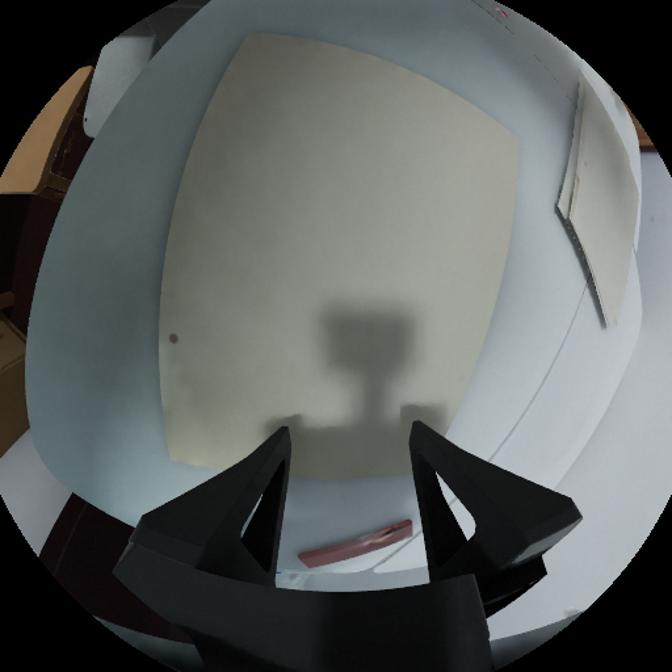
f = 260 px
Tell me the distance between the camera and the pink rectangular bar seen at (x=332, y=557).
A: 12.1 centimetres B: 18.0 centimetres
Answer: B
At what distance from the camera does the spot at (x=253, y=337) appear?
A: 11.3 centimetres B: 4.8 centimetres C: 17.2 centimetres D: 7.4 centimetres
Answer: A
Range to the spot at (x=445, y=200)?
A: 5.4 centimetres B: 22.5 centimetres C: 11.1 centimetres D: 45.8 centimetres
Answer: C
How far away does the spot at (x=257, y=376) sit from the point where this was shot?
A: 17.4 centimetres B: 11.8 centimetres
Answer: B
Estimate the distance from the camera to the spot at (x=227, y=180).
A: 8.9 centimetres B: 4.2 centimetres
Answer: A
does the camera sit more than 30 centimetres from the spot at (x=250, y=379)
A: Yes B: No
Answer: B
